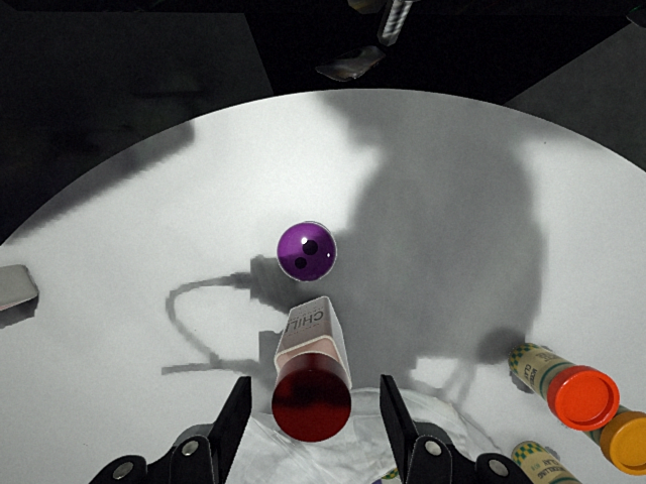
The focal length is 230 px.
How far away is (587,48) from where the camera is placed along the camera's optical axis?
0.345 meters

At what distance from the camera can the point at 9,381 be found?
0.763 feet

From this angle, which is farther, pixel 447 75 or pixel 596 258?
pixel 447 75

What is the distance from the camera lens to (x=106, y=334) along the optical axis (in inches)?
9.01

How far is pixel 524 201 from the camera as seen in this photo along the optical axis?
0.724 feet

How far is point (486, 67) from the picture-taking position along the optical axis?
0.386m

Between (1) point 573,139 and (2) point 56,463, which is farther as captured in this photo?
(2) point 56,463

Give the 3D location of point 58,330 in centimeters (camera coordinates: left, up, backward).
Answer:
(26.2, -8.7, -22.8)

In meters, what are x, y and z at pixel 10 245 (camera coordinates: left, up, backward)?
(0.298, -0.003, -0.220)

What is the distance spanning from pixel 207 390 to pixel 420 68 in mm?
549

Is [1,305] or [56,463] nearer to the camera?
[1,305]

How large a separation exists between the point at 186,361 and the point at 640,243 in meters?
0.464

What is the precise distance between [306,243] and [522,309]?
23.2cm

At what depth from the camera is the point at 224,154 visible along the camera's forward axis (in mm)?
214

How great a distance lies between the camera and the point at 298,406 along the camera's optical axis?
0.123 metres

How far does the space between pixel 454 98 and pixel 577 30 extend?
0.952 ft

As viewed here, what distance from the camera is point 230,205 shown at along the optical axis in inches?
8.60
